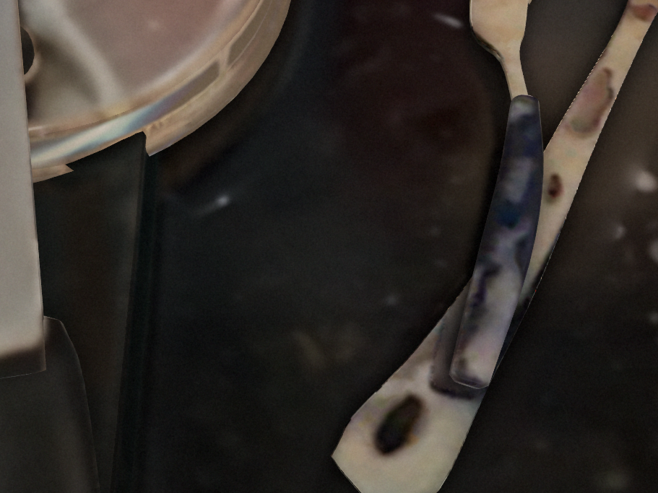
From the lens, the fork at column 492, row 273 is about 23.2 cm away.
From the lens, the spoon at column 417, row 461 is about 22.4 cm away.
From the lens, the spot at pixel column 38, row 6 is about 22.8 cm away.
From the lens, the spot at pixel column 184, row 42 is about 24.2 cm away.
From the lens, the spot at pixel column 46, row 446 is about 16.9 cm away.
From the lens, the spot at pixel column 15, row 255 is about 18.4 cm away.
